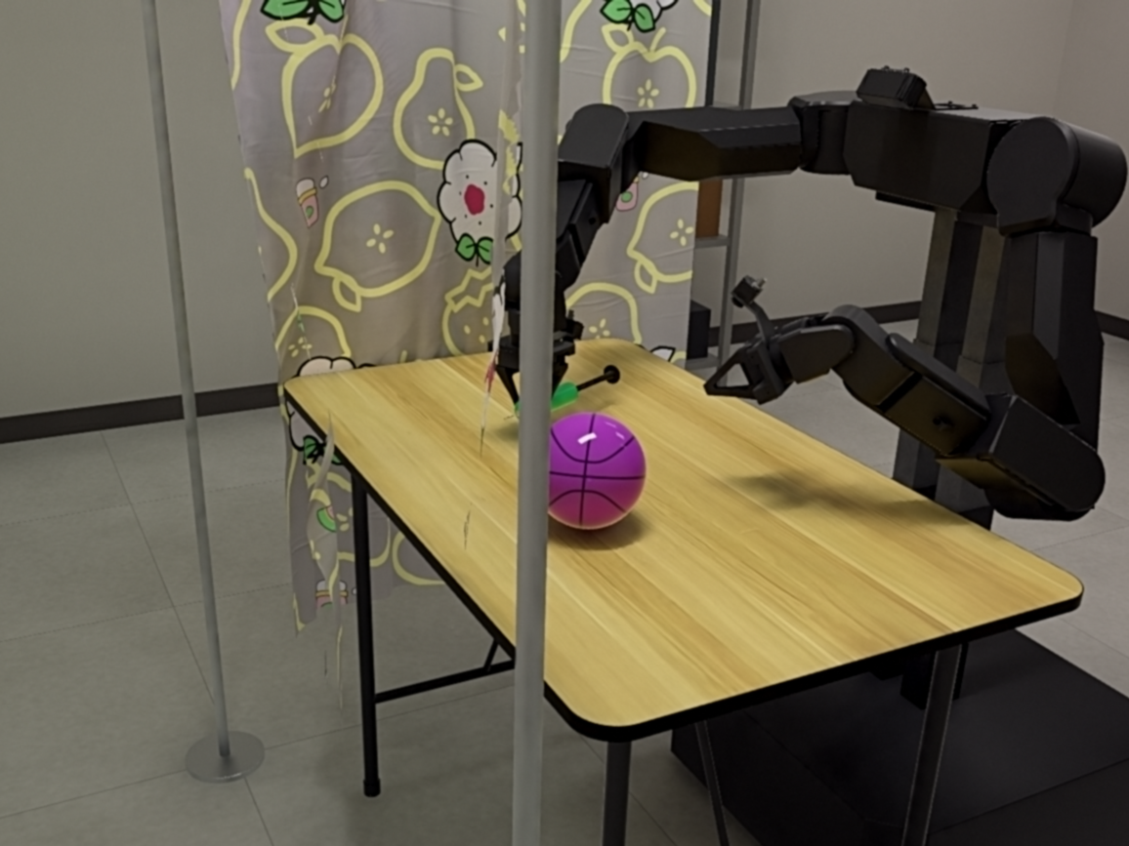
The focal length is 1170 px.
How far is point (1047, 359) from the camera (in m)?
1.37
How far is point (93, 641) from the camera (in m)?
2.48
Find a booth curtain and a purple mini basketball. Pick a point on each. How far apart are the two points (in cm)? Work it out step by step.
Booth curtain: pixel (263, 50), depth ≈ 156.4 cm
Purple mini basketball: pixel (596, 470), depth ≈ 126.1 cm
Offset across the image ≈ 70.8 cm
Depth offset = 156.4 − 126.1 = 30.3 cm
Distance = √(offset across the image² + depth offset²) = √(70.8² + 30.3²) = 77.0 cm
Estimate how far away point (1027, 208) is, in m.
1.38
